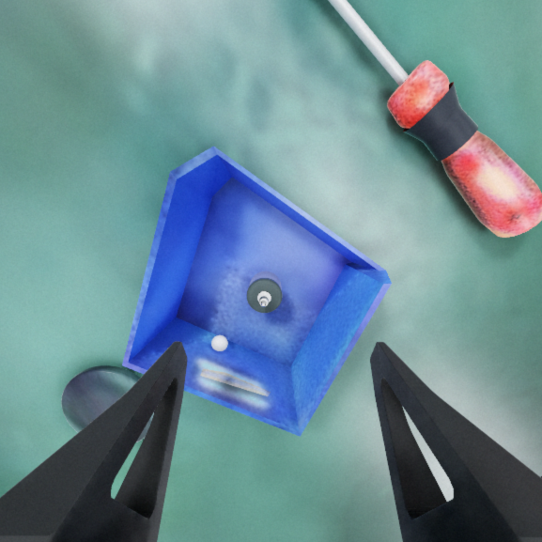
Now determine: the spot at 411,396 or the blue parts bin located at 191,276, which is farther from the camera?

The blue parts bin located at 191,276.

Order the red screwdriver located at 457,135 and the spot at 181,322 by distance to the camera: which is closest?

The red screwdriver located at 457,135.

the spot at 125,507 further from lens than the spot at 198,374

No.

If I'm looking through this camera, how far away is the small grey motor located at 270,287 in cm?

16.7 centimeters.

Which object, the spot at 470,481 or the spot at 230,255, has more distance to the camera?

The spot at 230,255.

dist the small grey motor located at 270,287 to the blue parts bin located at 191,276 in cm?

5.8 centimeters.

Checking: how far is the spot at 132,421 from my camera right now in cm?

8.1 centimeters.

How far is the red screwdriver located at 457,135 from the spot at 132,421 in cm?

19.0 centimeters.

